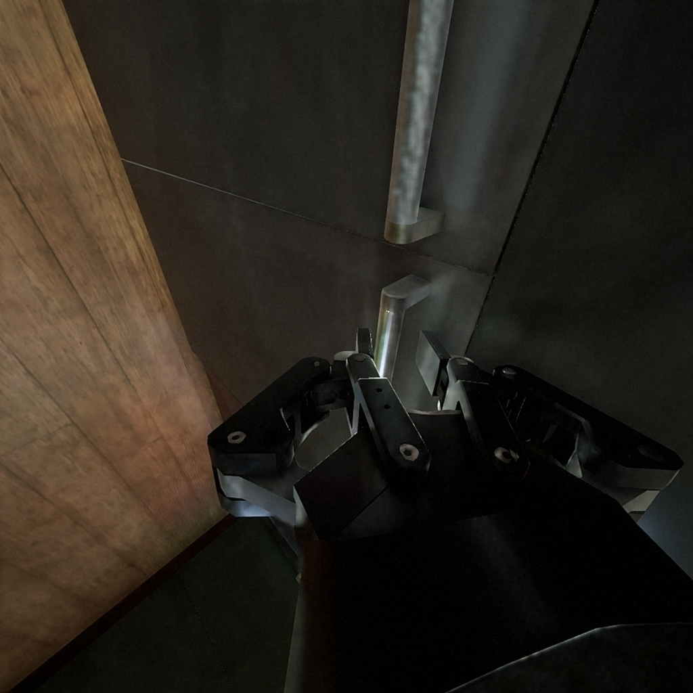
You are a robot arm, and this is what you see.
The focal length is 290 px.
### How far away does the spot at [145, 243] sit from the point where this was shot in centimeters?
63.0 centimeters

### What's the camera depth reading for the spot at [553, 38] in centimeters?
9.5 centimeters

### When you look at this picture and think about how far things are from the camera, which would you say is nearer, the spot at [505, 193] or the spot at [162, 39]?
the spot at [505, 193]

